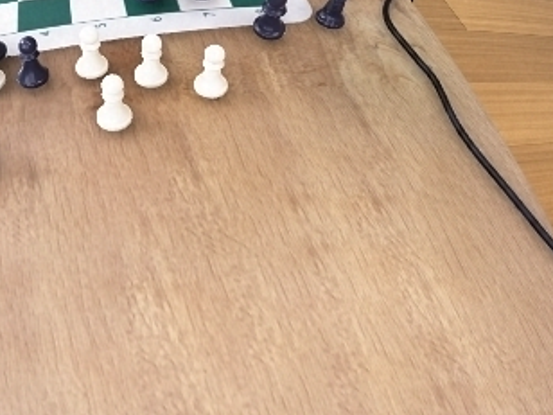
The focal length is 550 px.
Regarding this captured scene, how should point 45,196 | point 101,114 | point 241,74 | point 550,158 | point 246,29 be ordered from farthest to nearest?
point 550,158
point 246,29
point 241,74
point 101,114
point 45,196

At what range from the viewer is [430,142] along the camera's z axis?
34.4 centimetres

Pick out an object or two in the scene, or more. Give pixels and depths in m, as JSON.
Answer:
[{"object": "black cable", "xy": [442, 97], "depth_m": 0.365}]

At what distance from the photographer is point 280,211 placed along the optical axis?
292 millimetres

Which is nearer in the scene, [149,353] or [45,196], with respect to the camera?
[149,353]

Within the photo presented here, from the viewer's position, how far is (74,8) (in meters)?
0.355

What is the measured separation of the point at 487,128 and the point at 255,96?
0.536 ft

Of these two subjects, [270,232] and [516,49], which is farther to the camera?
[516,49]

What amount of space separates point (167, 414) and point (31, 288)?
3.48 inches

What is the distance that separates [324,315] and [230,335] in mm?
47

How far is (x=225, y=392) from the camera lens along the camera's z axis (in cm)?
23.2

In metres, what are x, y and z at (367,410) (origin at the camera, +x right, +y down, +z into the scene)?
(0.042, 0.093, 0.239)

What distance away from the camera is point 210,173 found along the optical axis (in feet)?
0.975

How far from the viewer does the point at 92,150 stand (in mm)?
292

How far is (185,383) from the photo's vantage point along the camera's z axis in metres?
0.231

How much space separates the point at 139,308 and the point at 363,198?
13.8 cm

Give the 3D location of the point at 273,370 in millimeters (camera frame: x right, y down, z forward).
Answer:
(-1, 74, 242)

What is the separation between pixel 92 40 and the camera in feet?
0.985
